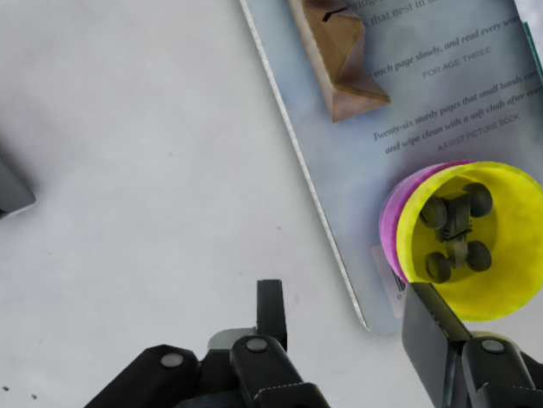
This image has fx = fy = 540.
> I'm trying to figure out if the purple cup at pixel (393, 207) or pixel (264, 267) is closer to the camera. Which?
The purple cup at pixel (393, 207)
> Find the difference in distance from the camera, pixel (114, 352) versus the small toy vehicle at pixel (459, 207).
Approx. 1.6 inches
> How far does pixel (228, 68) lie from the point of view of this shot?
Approx. 9.4 inches
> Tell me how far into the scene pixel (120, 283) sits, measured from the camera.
Approx. 9.6 inches
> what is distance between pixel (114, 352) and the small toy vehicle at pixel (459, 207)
Approx. 6.4 inches
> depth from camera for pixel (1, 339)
Approx. 9.5 inches
